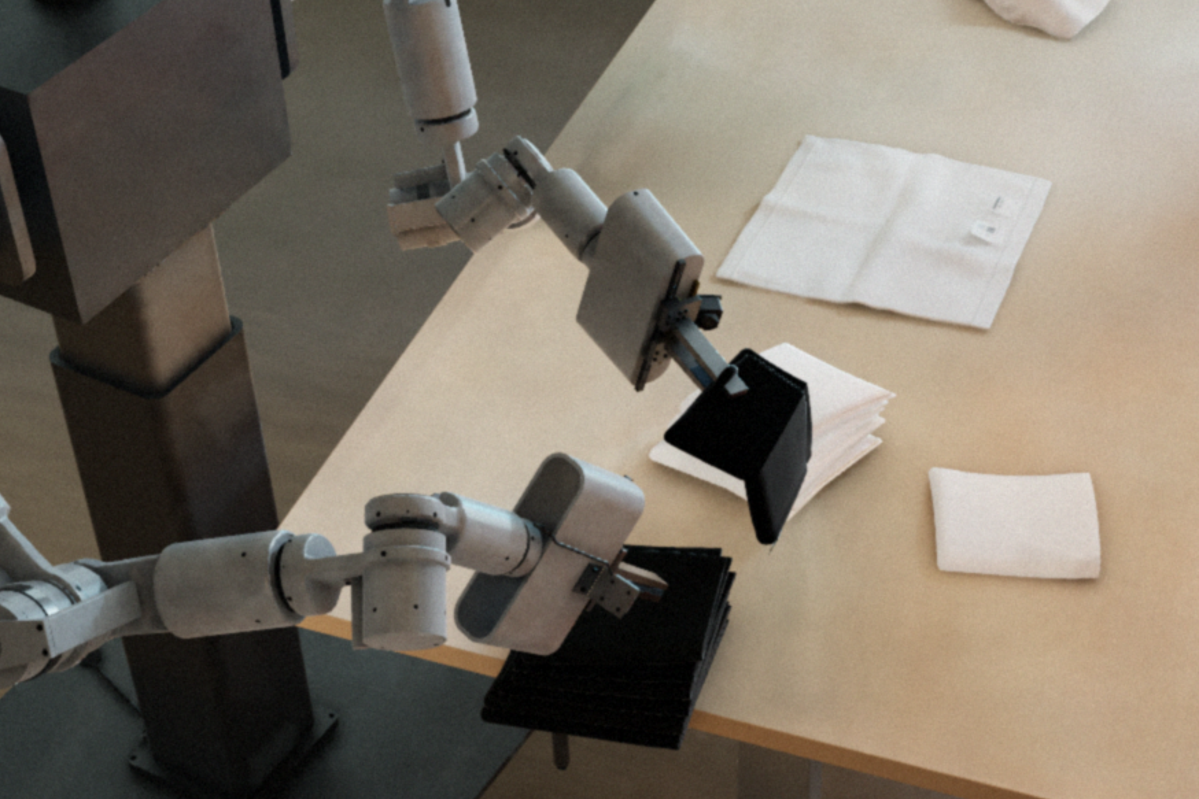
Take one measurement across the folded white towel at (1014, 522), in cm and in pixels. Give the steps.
Actual size ≈ 15.4 cm
Edge pixels: (934, 520), (1098, 526)
Size in pixels = √((1098 - 934)² + (526 - 520)²) = 164 px
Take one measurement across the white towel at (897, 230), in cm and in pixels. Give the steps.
Actual size ≈ 30.0 cm
Edge pixels: (758, 207), (1021, 252)
Size in pixels = √((1021 - 758)² + (252 - 207)²) = 267 px
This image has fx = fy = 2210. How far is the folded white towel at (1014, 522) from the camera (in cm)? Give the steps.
Distance = focal length · actual size / size in pixels = 2210 · 15.4 / 164 = 207.5 cm
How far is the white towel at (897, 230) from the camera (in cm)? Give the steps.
Distance = focal length · actual size / size in pixels = 2210 · 30.0 / 267 = 248.3 cm
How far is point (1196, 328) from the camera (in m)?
2.346
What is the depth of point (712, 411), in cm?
189.1
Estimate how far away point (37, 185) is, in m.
1.814
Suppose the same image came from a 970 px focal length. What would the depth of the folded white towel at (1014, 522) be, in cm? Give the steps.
Distance = focal length · actual size / size in pixels = 970 · 15.4 / 164 = 91.1 cm
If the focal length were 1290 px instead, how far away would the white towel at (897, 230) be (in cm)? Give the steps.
Distance = focal length · actual size / size in pixels = 1290 · 30.0 / 267 = 144.9 cm
